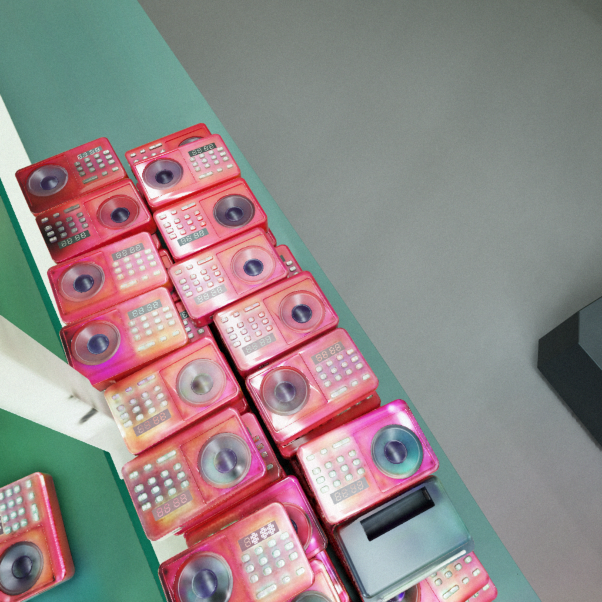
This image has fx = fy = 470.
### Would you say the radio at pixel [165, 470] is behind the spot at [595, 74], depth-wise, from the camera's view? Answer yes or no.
no

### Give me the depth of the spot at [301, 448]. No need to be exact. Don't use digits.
forty-two centimetres

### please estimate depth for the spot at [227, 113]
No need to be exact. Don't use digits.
one hundred seventy-six centimetres

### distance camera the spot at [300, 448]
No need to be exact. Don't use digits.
forty-two centimetres

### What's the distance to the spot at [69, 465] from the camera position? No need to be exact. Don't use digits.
fifty-four centimetres

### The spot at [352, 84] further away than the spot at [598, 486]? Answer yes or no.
yes

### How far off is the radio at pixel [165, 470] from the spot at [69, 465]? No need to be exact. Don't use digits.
twenty centimetres

